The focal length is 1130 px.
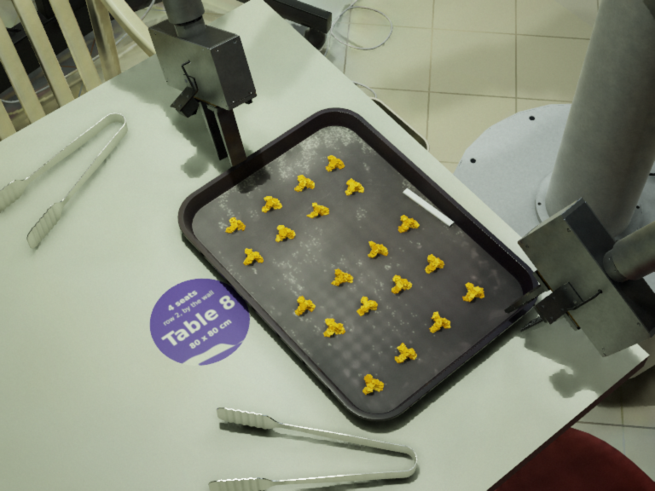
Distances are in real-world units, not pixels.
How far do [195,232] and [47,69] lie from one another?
652 millimetres

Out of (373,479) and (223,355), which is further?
(223,355)

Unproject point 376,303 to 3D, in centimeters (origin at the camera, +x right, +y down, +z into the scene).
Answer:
(6.2, 7.2, 141.8)

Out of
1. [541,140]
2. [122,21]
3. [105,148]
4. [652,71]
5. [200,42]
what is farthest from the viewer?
[541,140]

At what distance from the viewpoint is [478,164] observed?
2.13 metres

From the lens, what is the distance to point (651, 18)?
1.56m

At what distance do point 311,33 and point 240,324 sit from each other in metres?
1.35

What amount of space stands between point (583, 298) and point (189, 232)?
51.3 cm

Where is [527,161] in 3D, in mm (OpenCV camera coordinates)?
(379, -159, 2134)

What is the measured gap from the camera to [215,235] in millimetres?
1478

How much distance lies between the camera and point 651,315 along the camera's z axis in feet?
4.03

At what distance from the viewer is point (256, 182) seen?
5.005ft

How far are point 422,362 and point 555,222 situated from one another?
26.0 centimetres

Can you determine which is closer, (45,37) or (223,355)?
(223,355)

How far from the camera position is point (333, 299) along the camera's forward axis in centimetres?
142.6

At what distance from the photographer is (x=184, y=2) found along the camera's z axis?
137.6 centimetres

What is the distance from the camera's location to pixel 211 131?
4.908 ft

